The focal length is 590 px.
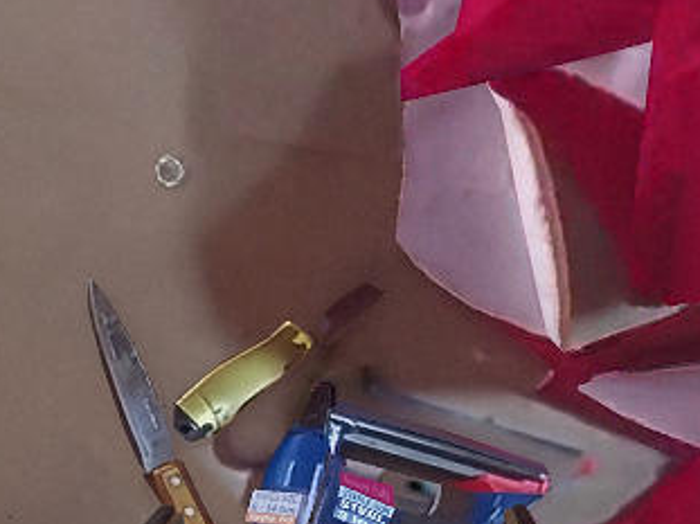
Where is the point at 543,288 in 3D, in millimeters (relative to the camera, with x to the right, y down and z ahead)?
(158, 24, 466)

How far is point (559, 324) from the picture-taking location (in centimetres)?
45.5

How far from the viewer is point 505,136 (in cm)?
46.6

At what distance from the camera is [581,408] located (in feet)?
1.550

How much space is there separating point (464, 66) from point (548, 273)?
16.9 cm

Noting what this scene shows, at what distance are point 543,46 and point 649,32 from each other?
0.232 feet

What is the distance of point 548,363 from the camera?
473 millimetres

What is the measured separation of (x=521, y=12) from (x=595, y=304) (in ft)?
0.701

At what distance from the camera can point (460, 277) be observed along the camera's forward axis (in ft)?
1.562

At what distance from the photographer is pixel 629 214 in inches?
17.22

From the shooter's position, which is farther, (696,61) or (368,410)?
(368,410)

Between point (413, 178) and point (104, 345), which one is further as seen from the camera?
point (104, 345)

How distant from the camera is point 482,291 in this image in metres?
0.475

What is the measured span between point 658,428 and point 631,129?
24.6 centimetres

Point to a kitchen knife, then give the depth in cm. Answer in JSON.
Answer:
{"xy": [115, 342], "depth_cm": 50.7}

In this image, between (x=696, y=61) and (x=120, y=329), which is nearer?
(x=696, y=61)

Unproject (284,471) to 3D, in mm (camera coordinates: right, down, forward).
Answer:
(-52, 173, 469)

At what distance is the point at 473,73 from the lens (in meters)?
0.406
